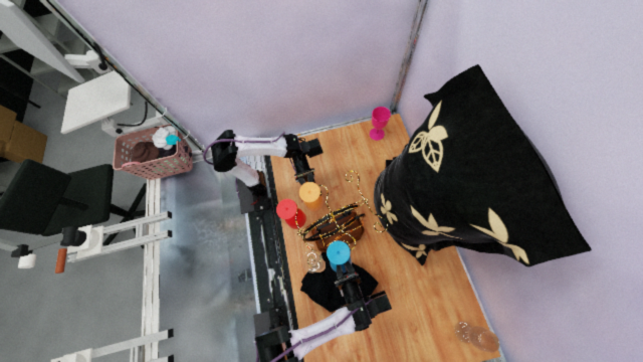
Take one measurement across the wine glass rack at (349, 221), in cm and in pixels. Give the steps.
Actual size ≈ 27.1 cm
Edge pixels: (301, 236), (367, 199)
Apparent size = √((367 − 301)² + (236 − 199)²) = 76 px
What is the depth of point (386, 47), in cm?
103.4
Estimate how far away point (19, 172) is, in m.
1.215
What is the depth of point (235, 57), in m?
0.911
